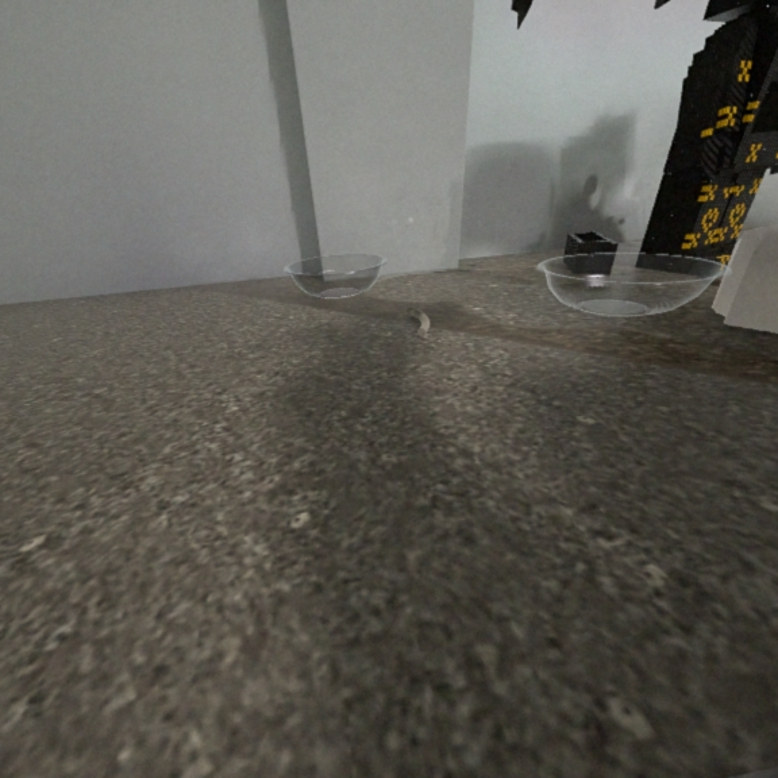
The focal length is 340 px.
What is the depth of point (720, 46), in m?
0.395
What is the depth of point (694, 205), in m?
0.481
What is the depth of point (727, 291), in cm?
36.2
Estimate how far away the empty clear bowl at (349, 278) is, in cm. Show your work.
True size ≈ 14.0 cm
Edges: (291, 276), (379, 276)
Size in pixels = 379 − 291 = 88 px
Distance from the camera = focal length × true size / size in pixels = 340 × 14.0 / 88 = 54.1 cm
